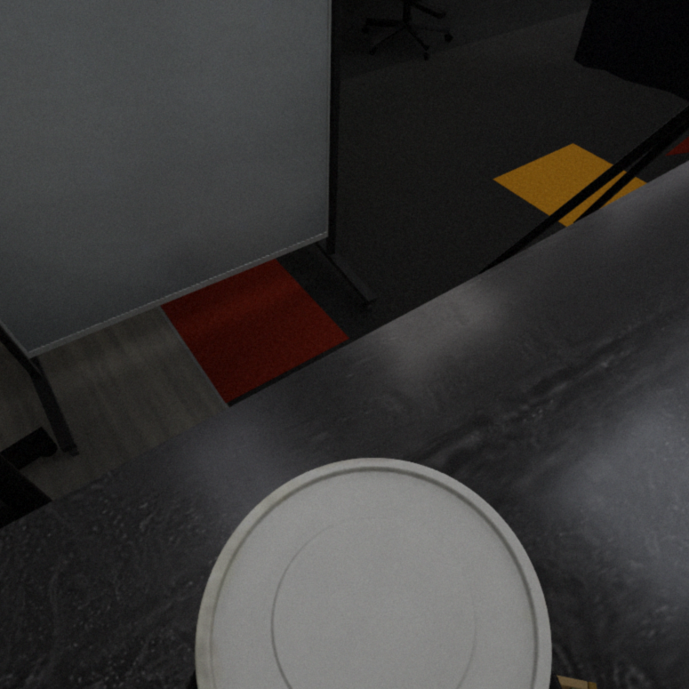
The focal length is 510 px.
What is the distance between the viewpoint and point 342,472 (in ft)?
0.449

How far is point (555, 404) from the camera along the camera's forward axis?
490mm

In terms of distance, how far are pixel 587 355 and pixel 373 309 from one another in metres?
1.436

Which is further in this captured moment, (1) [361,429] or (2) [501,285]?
(2) [501,285]

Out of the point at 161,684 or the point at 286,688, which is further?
the point at 161,684

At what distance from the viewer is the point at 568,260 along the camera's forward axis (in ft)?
2.065

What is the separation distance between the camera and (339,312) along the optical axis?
194.6 cm

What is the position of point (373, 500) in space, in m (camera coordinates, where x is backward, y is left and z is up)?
(-0.131, -0.008, -0.041)

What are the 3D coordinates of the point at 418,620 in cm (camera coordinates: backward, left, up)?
(-11.1, -1.7, -6.2)

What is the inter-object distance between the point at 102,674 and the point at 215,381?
1414 millimetres

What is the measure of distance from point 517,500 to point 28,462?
1497 mm

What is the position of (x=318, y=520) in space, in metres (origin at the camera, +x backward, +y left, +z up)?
(-0.129, 0.006, -0.045)

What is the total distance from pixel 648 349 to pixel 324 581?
0.534 meters

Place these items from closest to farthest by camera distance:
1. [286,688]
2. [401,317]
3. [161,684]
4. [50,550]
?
[286,688], [161,684], [50,550], [401,317]

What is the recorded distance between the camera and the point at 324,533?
0.126m

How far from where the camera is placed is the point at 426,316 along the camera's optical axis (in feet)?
1.877

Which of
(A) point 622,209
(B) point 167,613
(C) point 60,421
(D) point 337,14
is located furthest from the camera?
(C) point 60,421

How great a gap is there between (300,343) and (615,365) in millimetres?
1397

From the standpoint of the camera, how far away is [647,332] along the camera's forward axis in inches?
21.61

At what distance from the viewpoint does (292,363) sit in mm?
1788

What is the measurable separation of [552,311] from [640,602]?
1.015 feet

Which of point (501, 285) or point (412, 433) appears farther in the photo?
point (501, 285)

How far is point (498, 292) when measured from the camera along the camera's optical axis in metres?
0.595
